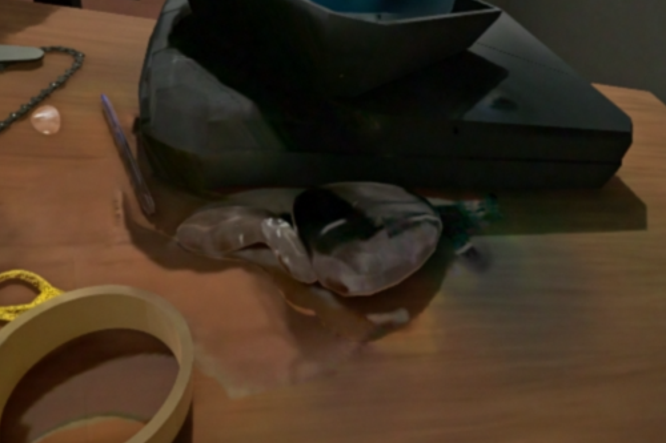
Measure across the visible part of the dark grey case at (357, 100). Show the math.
Physical size ≈ 44.9 cm
Edges: (139, 77), (632, 130)
Apparent size = √((632 - 139)² + (130 - 77)²) = 496 px
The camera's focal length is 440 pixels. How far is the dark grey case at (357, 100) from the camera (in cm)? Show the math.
Distance from the camera = focal length · physical size / apparent size = 440 · 44.9 / 496 = 39.8 cm
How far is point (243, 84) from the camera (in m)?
0.331
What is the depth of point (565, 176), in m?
0.443
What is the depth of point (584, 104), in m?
0.462
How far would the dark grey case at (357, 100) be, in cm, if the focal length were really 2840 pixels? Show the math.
Distance from the camera = focal length · physical size / apparent size = 2840 · 44.9 / 496 = 257.1 cm
